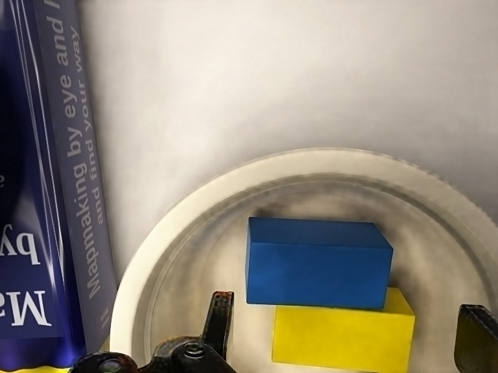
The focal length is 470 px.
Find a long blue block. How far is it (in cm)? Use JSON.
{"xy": [282, 276], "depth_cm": 19.2}
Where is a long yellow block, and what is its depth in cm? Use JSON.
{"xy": [384, 337], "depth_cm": 19.8}
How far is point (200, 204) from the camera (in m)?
0.161
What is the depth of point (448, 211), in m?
0.160
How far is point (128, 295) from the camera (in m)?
0.168
